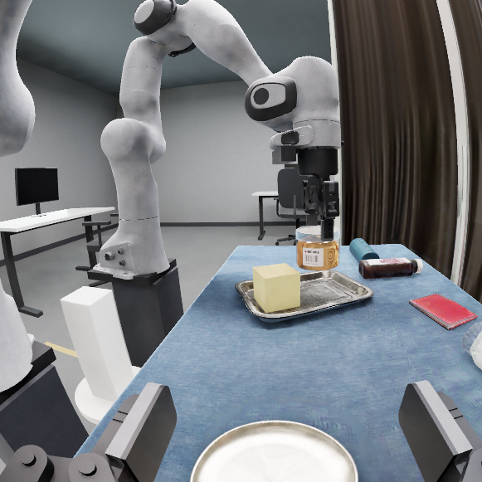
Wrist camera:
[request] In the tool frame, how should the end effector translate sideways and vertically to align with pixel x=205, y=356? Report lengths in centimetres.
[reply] Left 11.1cm and down 16.7cm
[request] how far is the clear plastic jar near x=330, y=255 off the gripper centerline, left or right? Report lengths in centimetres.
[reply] Right 8.5cm
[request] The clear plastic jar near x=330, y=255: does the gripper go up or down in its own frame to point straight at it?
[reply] Down
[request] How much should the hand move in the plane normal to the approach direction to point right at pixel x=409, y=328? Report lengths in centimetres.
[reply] Right 20.7cm and down 16.1cm
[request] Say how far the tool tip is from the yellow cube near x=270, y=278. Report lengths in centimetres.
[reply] About 40.2cm
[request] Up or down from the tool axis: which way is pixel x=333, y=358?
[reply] Down
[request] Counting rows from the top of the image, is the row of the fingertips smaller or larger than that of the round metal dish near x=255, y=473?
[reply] Smaller
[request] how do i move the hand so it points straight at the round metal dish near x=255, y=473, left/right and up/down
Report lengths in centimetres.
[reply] Left 2.5cm and down 16.4cm
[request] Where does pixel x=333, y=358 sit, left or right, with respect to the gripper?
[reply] Right
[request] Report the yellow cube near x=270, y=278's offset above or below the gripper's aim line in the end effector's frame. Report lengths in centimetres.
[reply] Down 9.7cm
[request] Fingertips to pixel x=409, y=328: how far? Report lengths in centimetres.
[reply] About 39.9cm
